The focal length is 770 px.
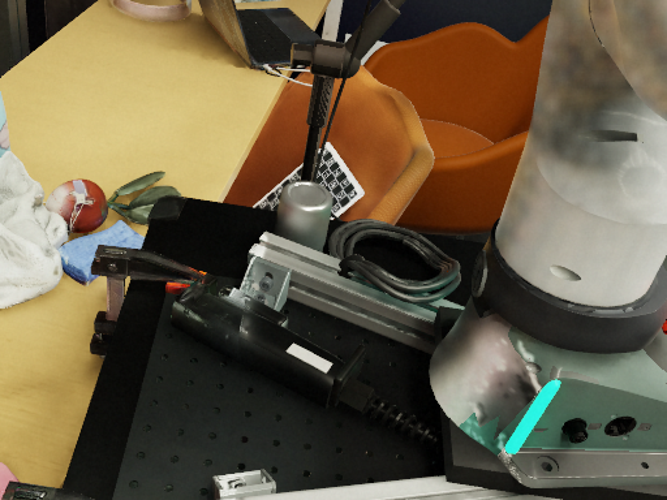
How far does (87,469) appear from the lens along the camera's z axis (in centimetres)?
57.9

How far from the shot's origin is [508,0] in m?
2.247

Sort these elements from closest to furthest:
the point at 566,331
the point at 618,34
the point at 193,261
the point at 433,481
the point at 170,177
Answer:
1. the point at 618,34
2. the point at 566,331
3. the point at 433,481
4. the point at 193,261
5. the point at 170,177

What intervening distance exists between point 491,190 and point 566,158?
1285 mm

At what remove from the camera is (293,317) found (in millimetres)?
727

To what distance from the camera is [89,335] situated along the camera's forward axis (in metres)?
0.910

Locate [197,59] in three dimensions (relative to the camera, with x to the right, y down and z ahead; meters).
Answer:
(-0.272, -0.381, 1.527)

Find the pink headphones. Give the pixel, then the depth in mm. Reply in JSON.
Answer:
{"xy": [143, 12], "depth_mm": 1610}

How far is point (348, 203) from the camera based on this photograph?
1395mm

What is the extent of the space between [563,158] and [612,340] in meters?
0.131

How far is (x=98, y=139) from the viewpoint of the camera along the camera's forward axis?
4.072 feet

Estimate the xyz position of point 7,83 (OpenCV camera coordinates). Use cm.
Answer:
(-56.8, -28.9, 133.2)

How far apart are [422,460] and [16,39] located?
122.9 cm

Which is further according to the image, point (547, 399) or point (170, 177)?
point (170, 177)

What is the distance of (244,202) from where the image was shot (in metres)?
1.655

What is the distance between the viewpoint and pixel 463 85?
2.143m

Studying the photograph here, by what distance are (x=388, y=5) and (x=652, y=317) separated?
436 millimetres

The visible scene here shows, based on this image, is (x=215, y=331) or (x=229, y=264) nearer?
(x=215, y=331)
